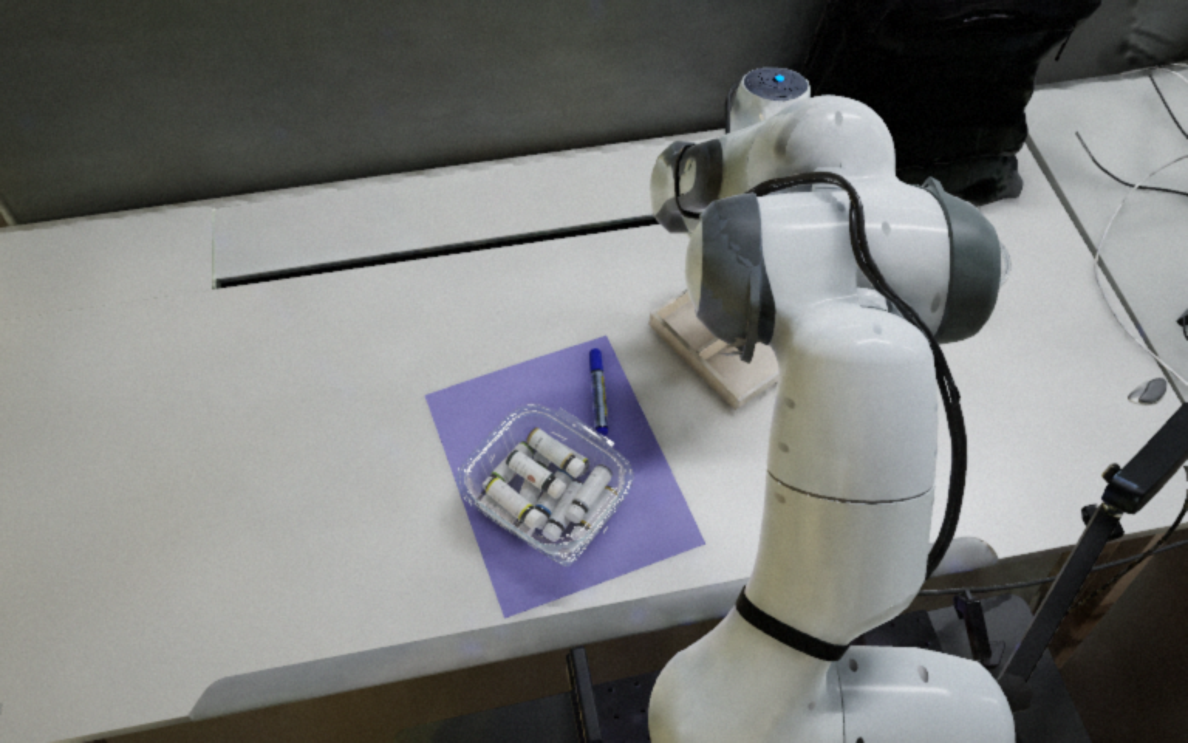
### width of the clear plastic box at (x=585, y=485)? (in mm)
185 millimeters

